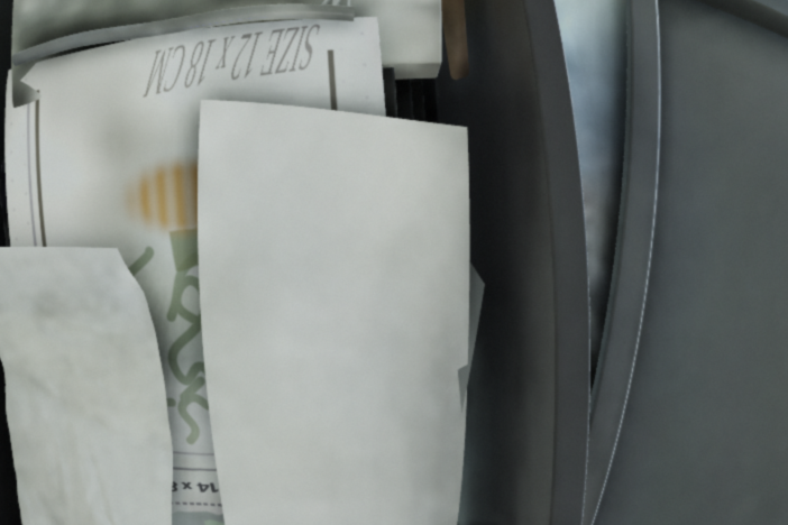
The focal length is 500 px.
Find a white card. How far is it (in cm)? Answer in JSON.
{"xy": [294, 230], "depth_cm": 14.3}
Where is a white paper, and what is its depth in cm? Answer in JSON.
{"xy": [119, 439], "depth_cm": 14.6}
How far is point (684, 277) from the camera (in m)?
0.218
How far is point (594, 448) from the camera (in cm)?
20.3
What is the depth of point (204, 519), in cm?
15.4
